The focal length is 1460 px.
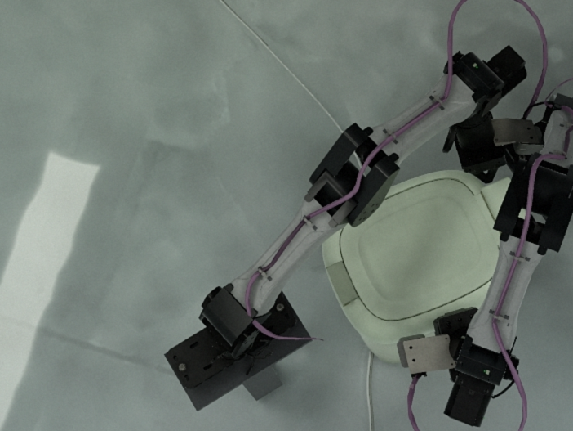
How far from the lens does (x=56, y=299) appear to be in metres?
2.716

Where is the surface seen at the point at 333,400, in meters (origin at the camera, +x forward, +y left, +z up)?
(2.626, -0.085, -0.332)

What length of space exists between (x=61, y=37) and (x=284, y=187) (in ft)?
1.767

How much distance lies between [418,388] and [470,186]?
491 mm

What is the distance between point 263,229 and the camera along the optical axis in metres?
2.715

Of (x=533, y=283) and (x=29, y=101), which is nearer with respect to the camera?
(x=533, y=283)

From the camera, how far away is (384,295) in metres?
2.246

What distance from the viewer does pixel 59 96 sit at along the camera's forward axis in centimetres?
281.6

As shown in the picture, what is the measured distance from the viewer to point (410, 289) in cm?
224.4

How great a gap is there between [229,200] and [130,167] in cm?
20.4

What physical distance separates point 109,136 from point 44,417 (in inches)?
21.43

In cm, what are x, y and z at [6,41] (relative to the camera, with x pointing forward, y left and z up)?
(285.4, 54.9, 34.1)

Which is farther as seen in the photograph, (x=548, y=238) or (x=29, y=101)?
(x=29, y=101)

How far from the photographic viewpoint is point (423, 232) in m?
2.264

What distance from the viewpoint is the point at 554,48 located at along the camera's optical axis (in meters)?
2.754

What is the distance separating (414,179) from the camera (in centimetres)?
230.3

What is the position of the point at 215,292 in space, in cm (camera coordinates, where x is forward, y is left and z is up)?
(214.3, 10.5, -11.3)

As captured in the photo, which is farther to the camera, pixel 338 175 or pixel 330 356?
pixel 330 356

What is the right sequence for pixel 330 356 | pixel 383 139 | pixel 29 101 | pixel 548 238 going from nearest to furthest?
pixel 548 238
pixel 383 139
pixel 330 356
pixel 29 101

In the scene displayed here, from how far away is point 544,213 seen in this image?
1.937 m

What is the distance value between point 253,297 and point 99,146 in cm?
78.9

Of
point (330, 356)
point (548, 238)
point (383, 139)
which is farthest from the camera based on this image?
point (330, 356)

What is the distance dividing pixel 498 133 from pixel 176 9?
859 millimetres
